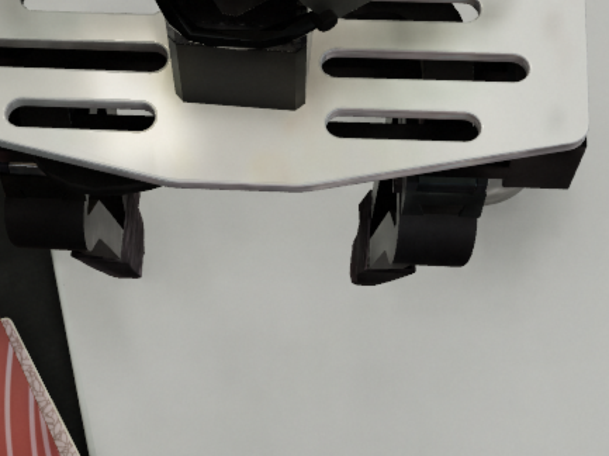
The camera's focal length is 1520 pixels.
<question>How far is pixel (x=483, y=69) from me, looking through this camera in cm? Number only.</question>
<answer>35.6</answer>
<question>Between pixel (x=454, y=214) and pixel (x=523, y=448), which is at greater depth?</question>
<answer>pixel (x=523, y=448)</answer>
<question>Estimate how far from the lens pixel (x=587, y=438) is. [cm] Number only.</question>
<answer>54.1</answer>
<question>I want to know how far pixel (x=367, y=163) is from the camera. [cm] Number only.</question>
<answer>32.8</answer>
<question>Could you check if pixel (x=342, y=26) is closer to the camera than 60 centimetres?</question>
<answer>yep</answer>
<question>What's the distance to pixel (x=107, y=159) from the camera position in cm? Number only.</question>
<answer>32.7</answer>
